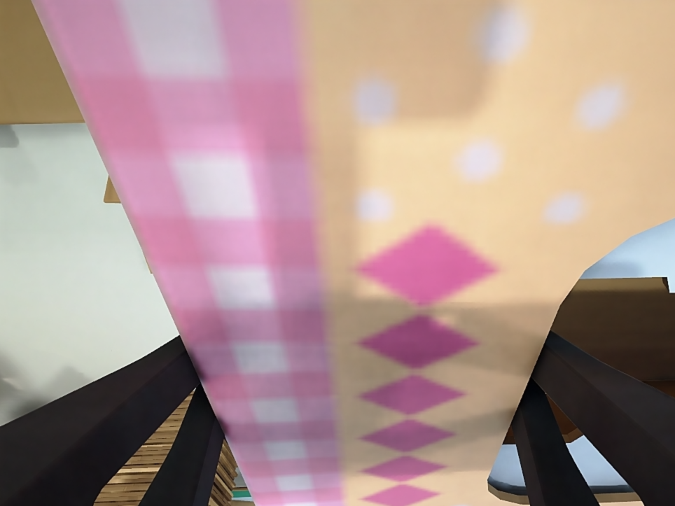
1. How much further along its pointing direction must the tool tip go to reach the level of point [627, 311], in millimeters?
79 mm
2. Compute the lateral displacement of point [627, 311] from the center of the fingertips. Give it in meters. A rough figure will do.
Right: 0.13 m
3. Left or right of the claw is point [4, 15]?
Left
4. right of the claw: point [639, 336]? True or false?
True
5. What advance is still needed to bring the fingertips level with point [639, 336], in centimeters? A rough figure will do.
8 cm
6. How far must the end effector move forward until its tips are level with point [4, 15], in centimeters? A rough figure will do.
25 cm
